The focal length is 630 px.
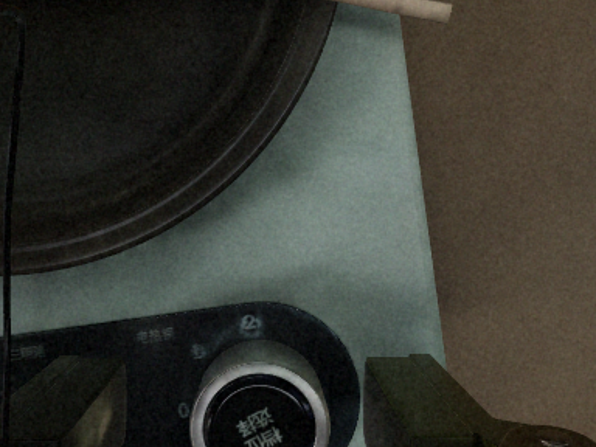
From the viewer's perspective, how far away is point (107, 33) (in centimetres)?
16.2

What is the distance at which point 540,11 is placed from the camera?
21.8cm

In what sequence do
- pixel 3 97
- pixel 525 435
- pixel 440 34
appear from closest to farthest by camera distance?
1. pixel 525 435
2. pixel 3 97
3. pixel 440 34

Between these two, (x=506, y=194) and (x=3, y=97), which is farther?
(x=506, y=194)

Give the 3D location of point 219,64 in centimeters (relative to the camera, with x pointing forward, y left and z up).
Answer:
(16.5, 2.1, 4.2)

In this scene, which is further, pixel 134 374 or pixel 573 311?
pixel 573 311

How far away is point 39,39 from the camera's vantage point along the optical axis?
0.16 metres

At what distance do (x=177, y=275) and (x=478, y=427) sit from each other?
0.09 metres

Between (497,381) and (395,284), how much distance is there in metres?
0.08

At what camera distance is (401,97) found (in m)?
0.16

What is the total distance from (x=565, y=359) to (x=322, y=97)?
133mm

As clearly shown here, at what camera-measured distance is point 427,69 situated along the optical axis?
8.54 inches

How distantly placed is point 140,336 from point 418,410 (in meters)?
0.08

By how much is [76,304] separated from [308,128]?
0.08 m

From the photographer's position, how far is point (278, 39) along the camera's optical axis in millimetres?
154

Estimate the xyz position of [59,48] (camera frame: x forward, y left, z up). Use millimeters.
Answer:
(162, 63, 46)

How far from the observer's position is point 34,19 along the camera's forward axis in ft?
0.53

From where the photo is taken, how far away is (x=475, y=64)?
0.22 metres

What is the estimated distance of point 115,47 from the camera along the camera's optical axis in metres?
0.16

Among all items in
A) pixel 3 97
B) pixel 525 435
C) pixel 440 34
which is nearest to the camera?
pixel 525 435

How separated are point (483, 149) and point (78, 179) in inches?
5.31

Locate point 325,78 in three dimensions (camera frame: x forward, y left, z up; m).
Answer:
(0.162, -0.007, 0.038)

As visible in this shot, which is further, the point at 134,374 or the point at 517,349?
the point at 517,349
